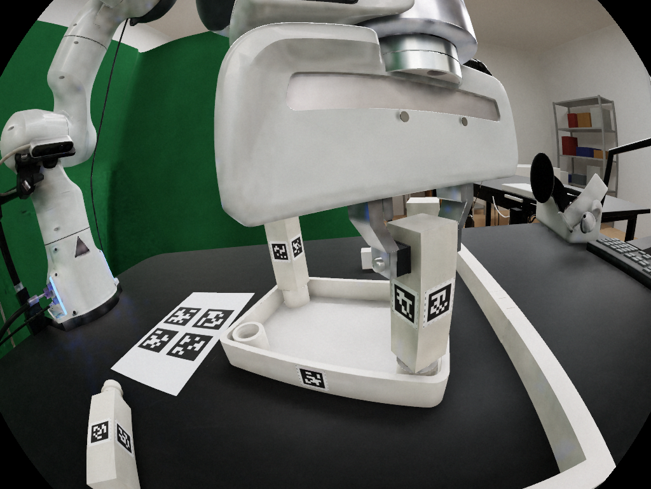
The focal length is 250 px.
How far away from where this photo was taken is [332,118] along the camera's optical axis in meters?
0.086

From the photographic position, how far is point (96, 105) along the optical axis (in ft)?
2.170

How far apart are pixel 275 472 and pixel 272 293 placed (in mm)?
211

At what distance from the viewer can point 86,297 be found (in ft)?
0.998

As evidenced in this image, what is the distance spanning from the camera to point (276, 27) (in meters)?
0.062

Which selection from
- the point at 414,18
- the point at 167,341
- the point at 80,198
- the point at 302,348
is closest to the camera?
the point at 414,18

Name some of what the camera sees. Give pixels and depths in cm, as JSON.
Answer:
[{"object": "keyboard", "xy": [610, 252], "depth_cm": 23.9}, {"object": "headset", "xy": [565, 202], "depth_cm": 30.9}, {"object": "white desk leg", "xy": [416, 294], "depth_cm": 13.2}]

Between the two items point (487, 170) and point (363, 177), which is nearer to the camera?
point (363, 177)

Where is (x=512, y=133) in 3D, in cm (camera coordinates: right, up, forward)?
(13.4, 7.9, 13.3)

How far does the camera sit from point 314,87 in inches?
3.27

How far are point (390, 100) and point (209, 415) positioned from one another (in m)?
0.253

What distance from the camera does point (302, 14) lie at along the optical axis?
0.063 metres

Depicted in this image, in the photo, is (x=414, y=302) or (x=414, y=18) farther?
(x=414, y=302)

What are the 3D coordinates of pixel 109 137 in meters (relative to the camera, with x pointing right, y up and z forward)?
(-0.990, 0.491, 0.781)

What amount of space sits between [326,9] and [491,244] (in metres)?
0.489

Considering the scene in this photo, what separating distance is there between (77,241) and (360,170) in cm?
50.2

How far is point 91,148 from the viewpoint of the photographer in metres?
0.343

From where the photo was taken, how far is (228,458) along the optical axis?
0.412ft
